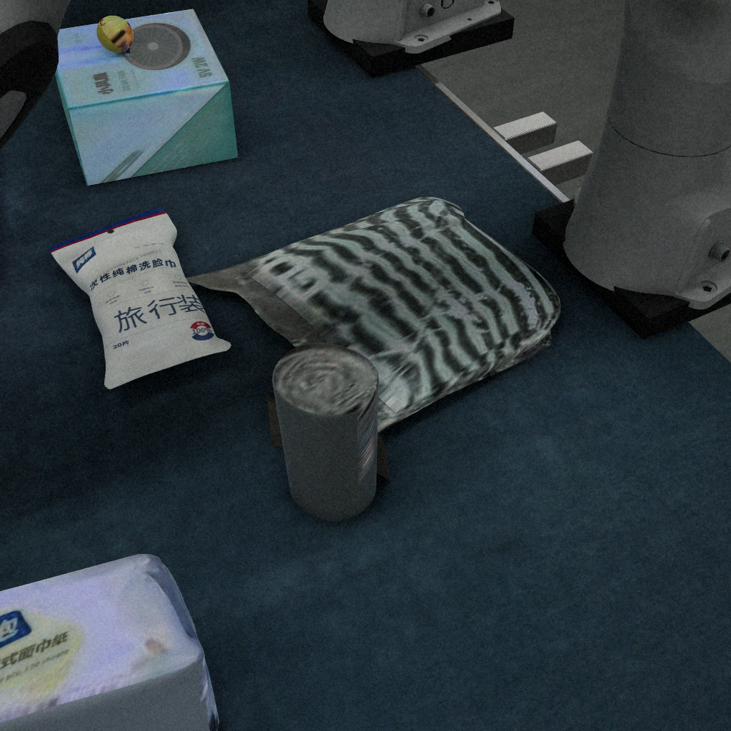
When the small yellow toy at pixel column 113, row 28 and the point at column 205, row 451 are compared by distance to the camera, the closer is the point at column 205, row 451.
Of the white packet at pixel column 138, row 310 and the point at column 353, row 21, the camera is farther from the point at column 353, row 21.
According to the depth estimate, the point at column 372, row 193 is 1023 mm from the camera.
